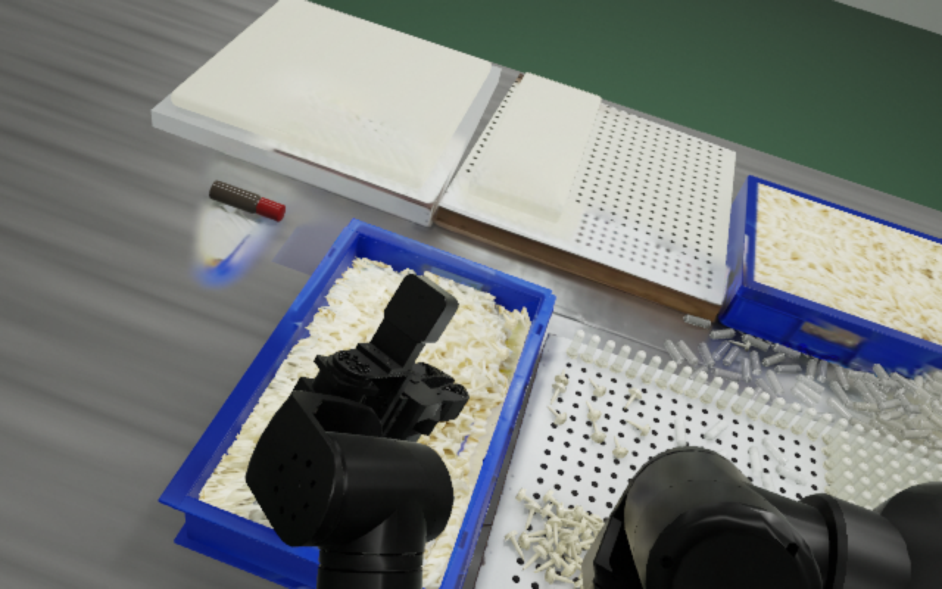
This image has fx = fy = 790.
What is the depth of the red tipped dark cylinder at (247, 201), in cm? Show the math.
True size ≈ 13.6 cm
Edge pixels: (210, 188), (283, 214)
Size in pixels = √((283 − 210)² + (214 − 188)²) = 77 px
Distance from the camera = focal length × true size ÷ size in pixels = 790 × 13.6 ÷ 77 = 139.5 cm
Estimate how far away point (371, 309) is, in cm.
119.4
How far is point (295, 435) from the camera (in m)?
0.542
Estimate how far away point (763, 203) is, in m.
1.556
